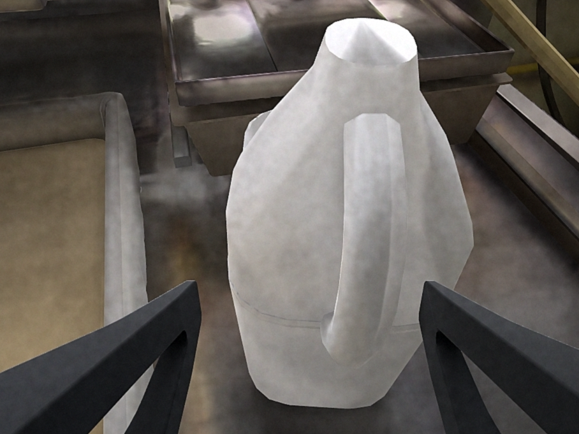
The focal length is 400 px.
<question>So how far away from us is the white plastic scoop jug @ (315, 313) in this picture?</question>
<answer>Maybe 17.9 cm.</answer>
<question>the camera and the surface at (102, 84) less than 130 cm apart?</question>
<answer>yes</answer>
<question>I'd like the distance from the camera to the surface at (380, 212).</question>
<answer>I'd estimate 11.9 cm.</answer>
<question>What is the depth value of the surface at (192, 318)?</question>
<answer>The depth is 11.1 cm.</answer>
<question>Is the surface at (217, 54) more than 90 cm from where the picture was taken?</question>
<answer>no</answer>
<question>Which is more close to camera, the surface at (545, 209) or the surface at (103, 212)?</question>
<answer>The surface at (103, 212) is closer to the camera.</answer>
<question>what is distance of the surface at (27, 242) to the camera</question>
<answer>About 30.1 cm from the camera.</answer>
